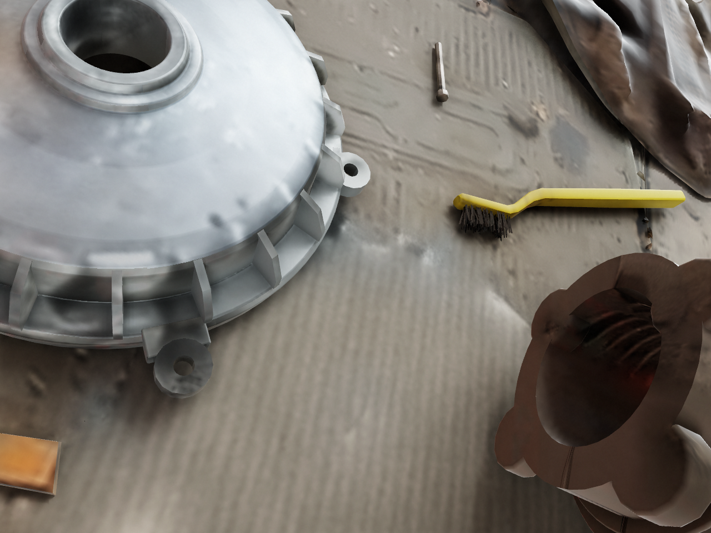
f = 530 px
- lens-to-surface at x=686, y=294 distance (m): 0.163
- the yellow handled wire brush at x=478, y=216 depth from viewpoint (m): 0.273
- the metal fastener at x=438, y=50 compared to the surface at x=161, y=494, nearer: surface at x=161, y=494
